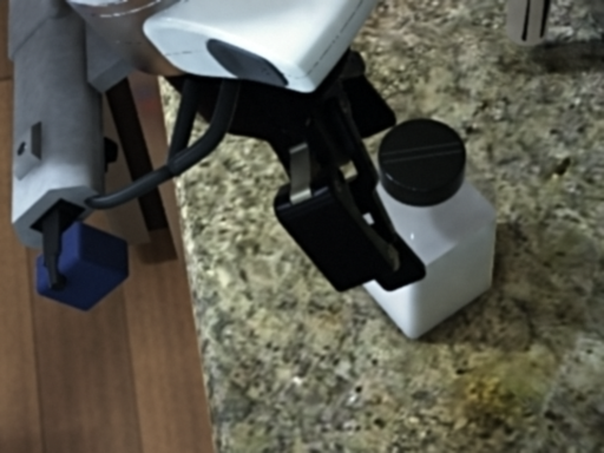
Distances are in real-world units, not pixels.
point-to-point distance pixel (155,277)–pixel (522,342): 1.158 meters
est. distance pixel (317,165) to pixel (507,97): 0.537 meters
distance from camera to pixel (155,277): 2.106 meters
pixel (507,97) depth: 1.116 meters
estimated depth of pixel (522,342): 1.007 meters
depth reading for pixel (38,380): 2.033 meters
